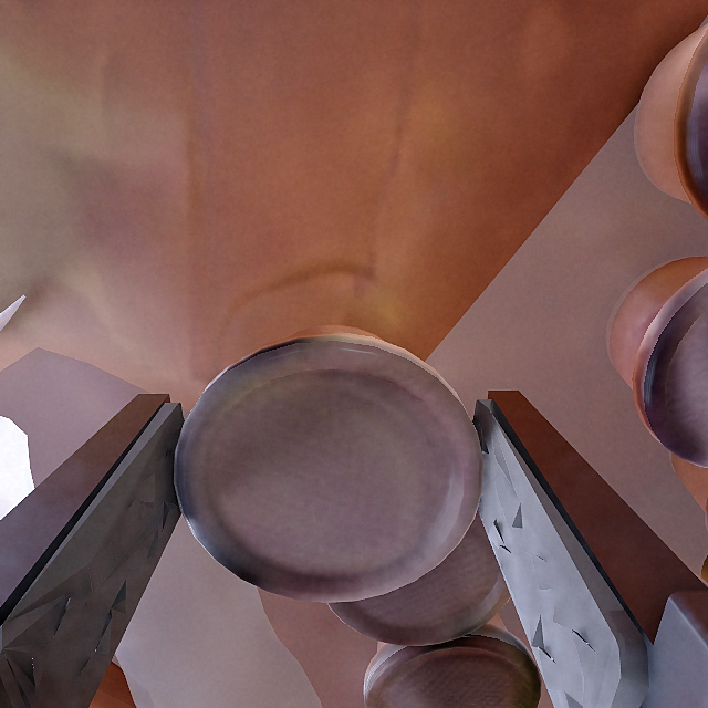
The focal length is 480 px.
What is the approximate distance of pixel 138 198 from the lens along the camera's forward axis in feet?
0.31

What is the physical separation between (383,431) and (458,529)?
0.70 inches

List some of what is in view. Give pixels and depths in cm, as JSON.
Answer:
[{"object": "small cup", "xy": [299, 477], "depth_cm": 6.4}]

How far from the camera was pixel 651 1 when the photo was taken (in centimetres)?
8.3

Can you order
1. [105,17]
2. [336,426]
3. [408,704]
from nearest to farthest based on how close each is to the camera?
[336,426] → [105,17] → [408,704]

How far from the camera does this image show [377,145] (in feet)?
0.30

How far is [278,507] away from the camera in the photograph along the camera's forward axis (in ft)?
0.21

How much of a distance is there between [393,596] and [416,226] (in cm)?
7.7

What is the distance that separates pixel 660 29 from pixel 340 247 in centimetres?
6.9

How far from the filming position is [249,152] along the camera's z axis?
0.298ft

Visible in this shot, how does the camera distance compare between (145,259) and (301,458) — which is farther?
(145,259)

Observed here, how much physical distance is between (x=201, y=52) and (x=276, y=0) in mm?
16

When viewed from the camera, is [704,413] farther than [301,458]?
Yes

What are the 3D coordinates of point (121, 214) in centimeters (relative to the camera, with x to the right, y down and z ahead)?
(-4.6, -2.8, 9.5)

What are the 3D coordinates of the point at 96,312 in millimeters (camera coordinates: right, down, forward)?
(-55, -9, 102)

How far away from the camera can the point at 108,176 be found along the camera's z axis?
0.09 meters

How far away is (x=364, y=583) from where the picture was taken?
6.9 cm

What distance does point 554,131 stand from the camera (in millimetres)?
91
